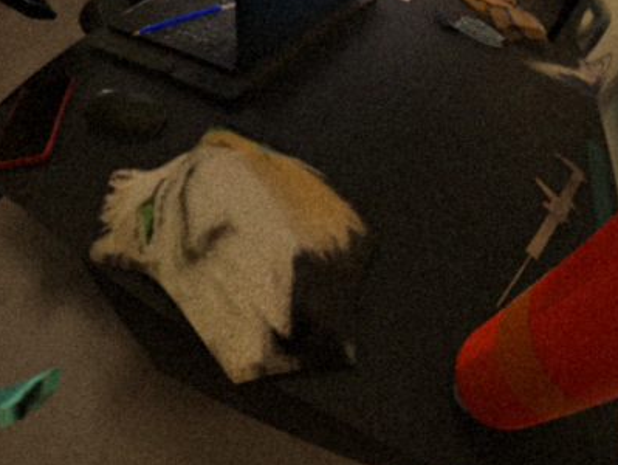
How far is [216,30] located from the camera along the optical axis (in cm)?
47.4

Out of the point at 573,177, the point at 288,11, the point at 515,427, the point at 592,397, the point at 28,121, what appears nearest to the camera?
the point at 592,397

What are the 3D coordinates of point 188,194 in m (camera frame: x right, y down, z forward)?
(-0.099, -0.032, 0.324)

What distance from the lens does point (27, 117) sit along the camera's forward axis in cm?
38.1

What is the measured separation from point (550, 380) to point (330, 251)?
203mm

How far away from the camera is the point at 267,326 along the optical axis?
29.3 centimetres

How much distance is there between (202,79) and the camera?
0.435 m

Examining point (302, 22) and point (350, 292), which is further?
point (302, 22)

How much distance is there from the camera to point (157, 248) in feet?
1.013

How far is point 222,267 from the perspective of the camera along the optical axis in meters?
0.305

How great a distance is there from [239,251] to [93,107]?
241mm

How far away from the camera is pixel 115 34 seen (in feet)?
1.555

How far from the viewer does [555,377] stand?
0.560ft

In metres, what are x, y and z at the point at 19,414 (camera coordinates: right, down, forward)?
(-0.271, 0.160, 0.281)

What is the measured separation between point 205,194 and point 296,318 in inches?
4.93

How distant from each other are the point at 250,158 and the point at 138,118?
0.138 metres

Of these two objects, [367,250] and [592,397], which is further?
[367,250]
